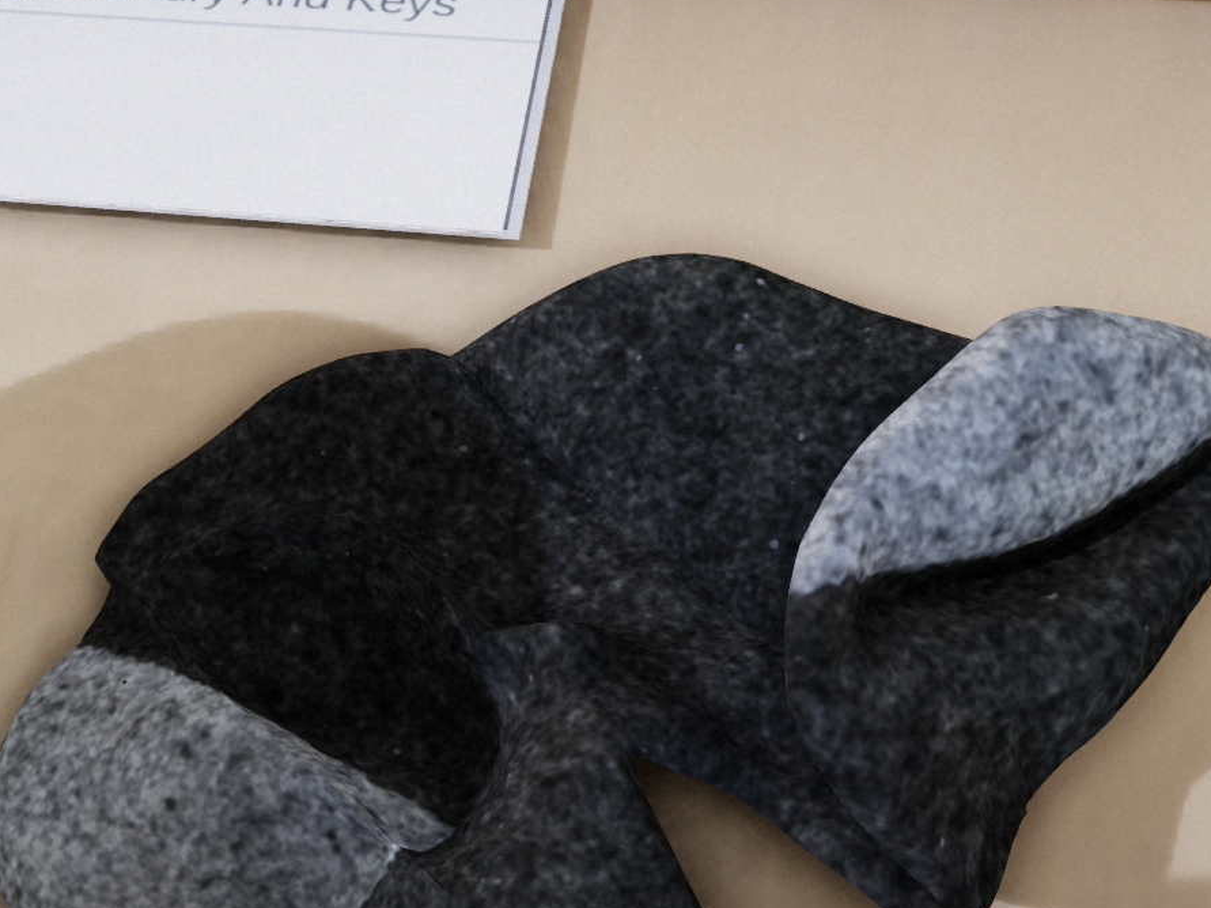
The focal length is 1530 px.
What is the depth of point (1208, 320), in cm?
19.9
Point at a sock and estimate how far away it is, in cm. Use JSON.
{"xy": [643, 475], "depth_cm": 18.1}
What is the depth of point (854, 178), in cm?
21.3
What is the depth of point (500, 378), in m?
0.191
